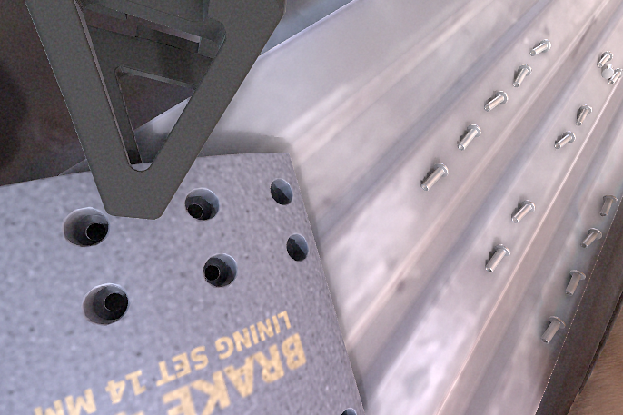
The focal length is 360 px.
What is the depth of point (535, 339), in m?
0.287
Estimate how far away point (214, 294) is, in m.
0.152
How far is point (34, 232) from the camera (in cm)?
13.0
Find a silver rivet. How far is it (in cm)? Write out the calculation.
Position in the image: (550, 331)
Opposite edges: (548, 343), (559, 317)
Span in the image = √((559 - 548)² + (343 - 317)²) = 28 px
Real span ≈ 2.3 cm
Depth = focal length · real span / span in the image = 360 · 2.3 / 28 = 29.6 cm
